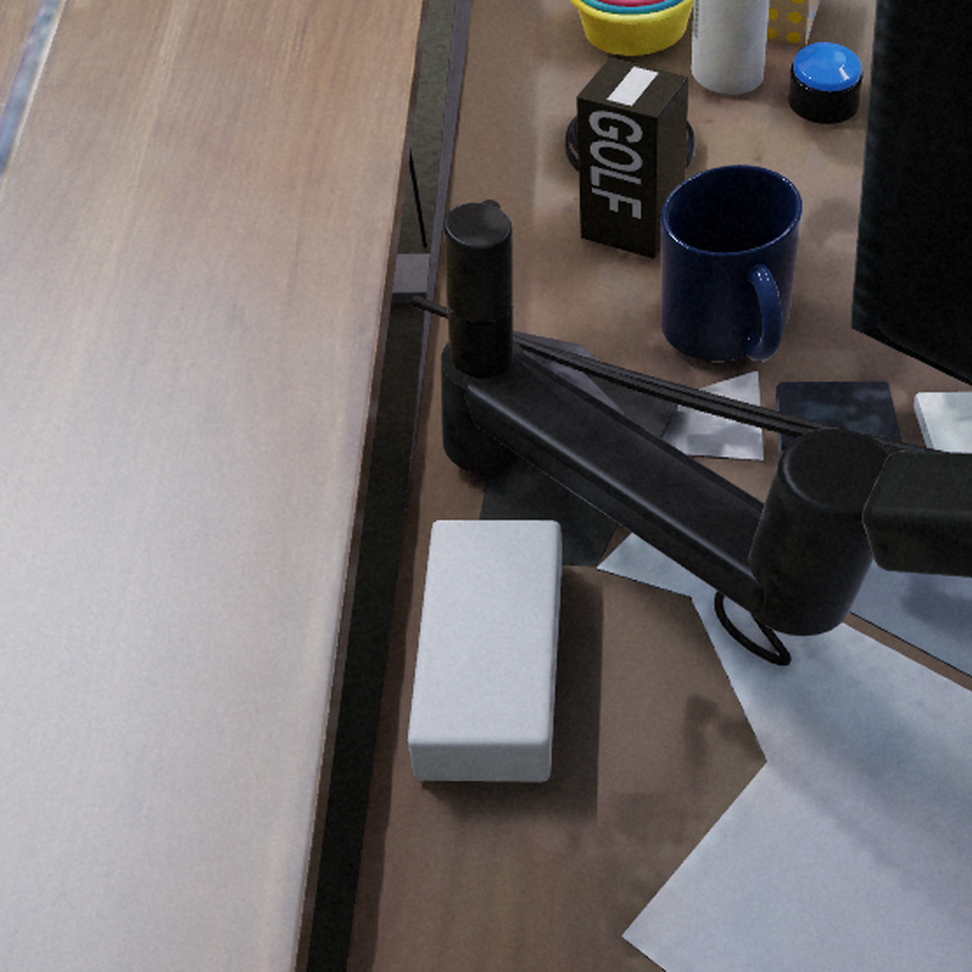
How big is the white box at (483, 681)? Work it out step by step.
Real size ≈ 14.5 cm
Opposite edges: (478, 780), (492, 520)
Size in the image = √((492 - 478)² + (780 - 520)²) = 260 px
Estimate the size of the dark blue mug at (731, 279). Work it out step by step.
Real size ≈ 11.9 cm
Opposite edges: (731, 164), (731, 360)
Size in the image = 360 - 164 = 196 px
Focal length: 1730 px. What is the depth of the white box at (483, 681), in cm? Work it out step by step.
Distance from the camera = focal length · real size / size in the image = 1730 · 14.5 / 260 = 96.5 cm
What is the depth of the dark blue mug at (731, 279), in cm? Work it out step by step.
Distance from the camera = focal length · real size / size in the image = 1730 · 11.9 / 196 = 105.0 cm
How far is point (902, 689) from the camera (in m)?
0.925
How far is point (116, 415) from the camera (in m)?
0.997
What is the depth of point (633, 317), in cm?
110.5
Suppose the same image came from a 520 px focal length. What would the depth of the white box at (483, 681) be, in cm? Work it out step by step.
Distance from the camera = focal length · real size / size in the image = 520 · 14.5 / 260 = 29.0 cm
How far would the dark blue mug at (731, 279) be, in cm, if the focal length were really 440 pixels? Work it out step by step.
Distance from the camera = focal length · real size / size in the image = 440 · 11.9 / 196 = 26.7 cm
